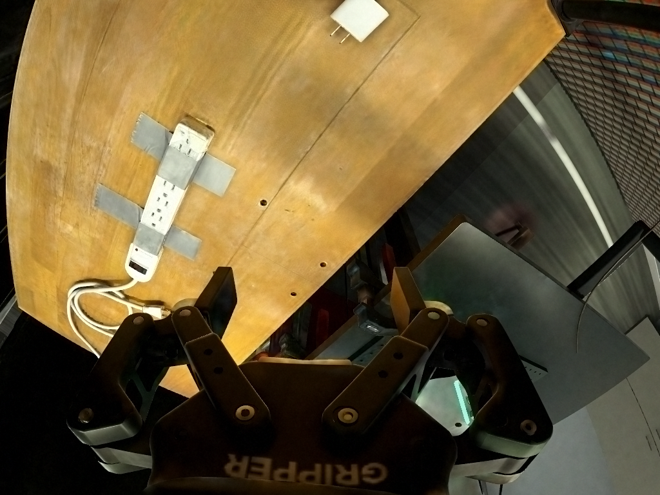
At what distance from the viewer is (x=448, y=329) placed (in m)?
0.116

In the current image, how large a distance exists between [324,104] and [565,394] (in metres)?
0.977

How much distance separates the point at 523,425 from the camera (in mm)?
68

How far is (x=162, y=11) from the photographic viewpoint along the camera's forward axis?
0.263 meters

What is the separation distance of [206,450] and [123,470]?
0.139 ft

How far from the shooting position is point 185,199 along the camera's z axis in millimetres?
416

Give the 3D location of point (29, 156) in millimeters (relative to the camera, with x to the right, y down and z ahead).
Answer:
(-482, -147, 352)

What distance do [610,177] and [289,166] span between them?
64.12 inches

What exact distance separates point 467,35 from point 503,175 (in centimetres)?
106.5

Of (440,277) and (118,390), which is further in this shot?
(440,277)

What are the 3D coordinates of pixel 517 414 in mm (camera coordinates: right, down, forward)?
(52, 46, 72)

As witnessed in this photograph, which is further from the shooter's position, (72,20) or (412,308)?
(72,20)

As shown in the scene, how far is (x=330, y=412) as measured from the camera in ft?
0.242

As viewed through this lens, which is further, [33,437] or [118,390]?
[33,437]

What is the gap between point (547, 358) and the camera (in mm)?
558

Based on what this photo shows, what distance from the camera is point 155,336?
0.360 ft

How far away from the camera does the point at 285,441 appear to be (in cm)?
7.1
